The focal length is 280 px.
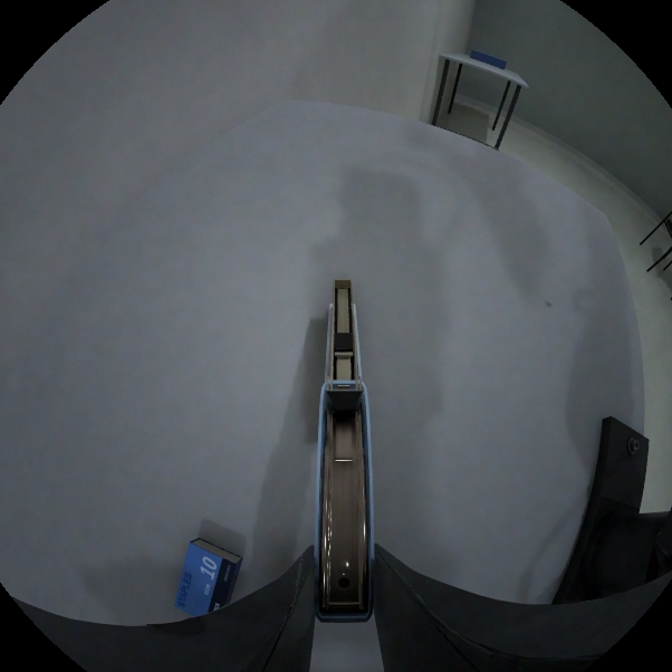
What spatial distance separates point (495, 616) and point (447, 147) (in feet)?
1.445

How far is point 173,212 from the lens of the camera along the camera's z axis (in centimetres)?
24.2

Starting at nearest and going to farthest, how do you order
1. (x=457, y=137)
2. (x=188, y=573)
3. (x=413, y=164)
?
(x=188, y=573) → (x=413, y=164) → (x=457, y=137)

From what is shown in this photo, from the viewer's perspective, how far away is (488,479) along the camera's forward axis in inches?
5.49

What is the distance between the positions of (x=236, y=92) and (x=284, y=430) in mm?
465

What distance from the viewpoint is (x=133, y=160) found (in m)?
0.228

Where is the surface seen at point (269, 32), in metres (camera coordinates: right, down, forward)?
(-0.105, -0.490, 0.258)

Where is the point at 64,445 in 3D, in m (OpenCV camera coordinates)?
(-0.213, 0.084, 0.136)

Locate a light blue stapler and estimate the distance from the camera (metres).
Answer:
(338, 546), 0.074 metres

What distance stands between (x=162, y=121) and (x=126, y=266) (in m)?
0.200

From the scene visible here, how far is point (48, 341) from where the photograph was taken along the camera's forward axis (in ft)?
0.575

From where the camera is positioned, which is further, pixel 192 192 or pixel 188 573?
pixel 192 192

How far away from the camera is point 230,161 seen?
11.22 inches

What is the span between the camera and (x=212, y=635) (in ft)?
0.064

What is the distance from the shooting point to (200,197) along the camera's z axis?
0.252 meters

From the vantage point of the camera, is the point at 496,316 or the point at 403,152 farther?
the point at 403,152

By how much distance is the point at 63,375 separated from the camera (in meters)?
0.161

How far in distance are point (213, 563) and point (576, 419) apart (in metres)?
0.258

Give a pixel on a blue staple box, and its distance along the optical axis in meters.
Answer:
(205, 578), 0.100 meters
